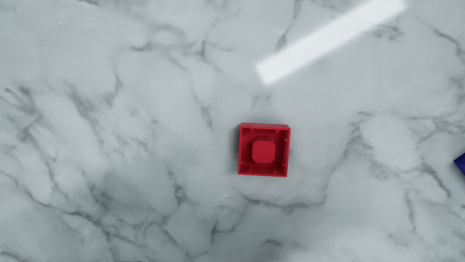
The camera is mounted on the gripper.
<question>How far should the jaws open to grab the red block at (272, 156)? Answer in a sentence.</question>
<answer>I'd say 1.2 inches.</answer>
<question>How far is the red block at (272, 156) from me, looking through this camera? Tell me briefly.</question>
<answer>Estimated at 6.7 inches.</answer>
